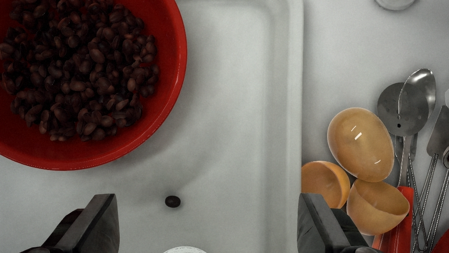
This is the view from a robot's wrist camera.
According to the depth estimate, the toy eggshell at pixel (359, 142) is 32.0 centimetres from the camera.
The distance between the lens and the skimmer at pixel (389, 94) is 36.3 centimetres.
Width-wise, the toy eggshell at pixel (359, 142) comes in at 4.5 centimetres.
